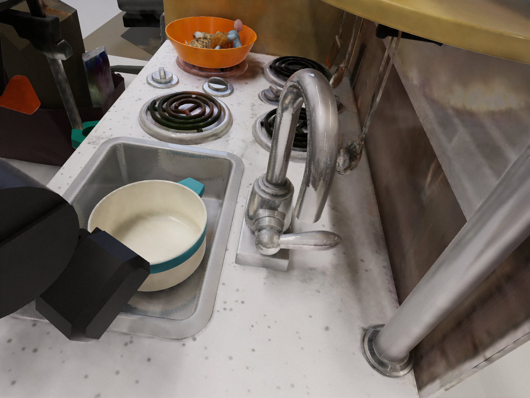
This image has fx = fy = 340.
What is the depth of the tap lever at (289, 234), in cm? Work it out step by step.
Actual size ~ 6.6 cm
Opposite edges: (255, 237), (330, 231)
Size in the image = sqrt((330 - 255)**2 + (237 - 231)**2) = 75 px
Depth = focal length * actual size / size in the image = 340 * 6.6 / 75 = 29.9 cm
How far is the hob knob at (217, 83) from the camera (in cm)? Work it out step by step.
Actual size ~ 3.6 cm
Opposite edges: (207, 81), (228, 86)
Size in the image = sqrt((228 - 207)**2 + (86 - 81)**2) = 22 px
Depth = focal length * actual size / size in the image = 340 * 3.6 / 22 = 55.6 cm
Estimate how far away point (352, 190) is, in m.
0.43
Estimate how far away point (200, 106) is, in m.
0.51
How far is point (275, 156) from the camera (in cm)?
28.5
